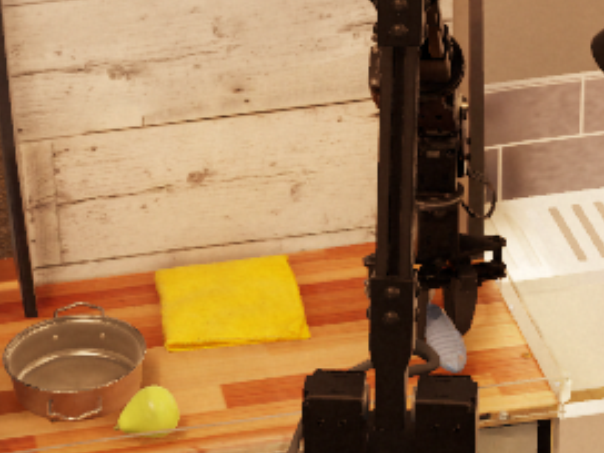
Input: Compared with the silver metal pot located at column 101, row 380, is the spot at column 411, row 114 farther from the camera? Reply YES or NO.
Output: NO.
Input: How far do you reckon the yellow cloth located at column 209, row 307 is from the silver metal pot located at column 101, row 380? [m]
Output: Approx. 0.11 m.
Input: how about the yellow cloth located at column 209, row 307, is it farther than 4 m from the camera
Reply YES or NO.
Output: NO.
